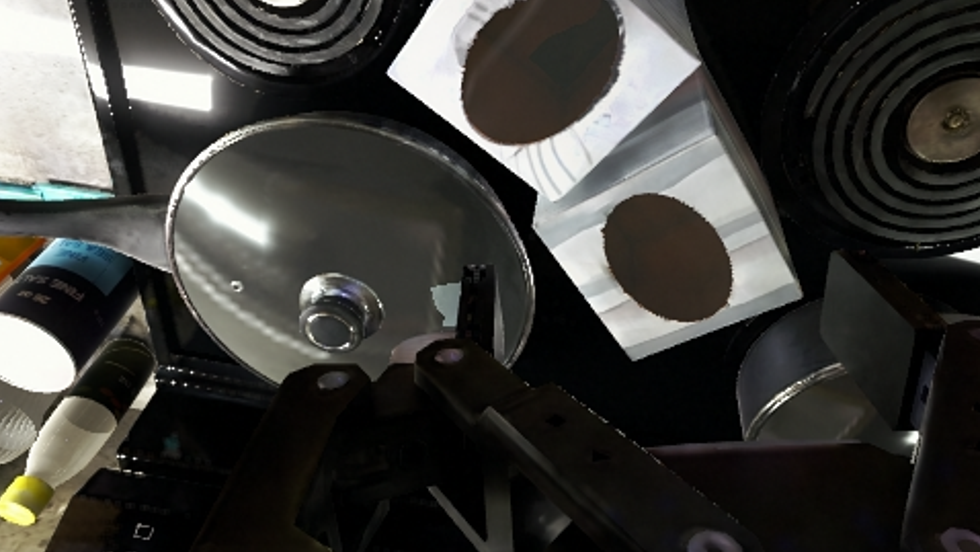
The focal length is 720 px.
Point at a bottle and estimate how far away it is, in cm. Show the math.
Location: (126, 368)
Endpoints: (41, 478), (141, 345)
Size in the image = sqrt((141 - 41)**2 + (478 - 345)**2) = 166 px
True size ~ 16.0 cm
Depth = focal length * true size / size in the image = 720 * 16.0 / 166 = 69.4 cm
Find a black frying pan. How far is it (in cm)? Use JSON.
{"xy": [107, 222], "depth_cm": 51.0}
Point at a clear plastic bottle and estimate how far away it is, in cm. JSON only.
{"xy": [13, 425], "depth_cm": 60.5}
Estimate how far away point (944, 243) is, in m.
0.530
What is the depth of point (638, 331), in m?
0.448
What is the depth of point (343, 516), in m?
0.118
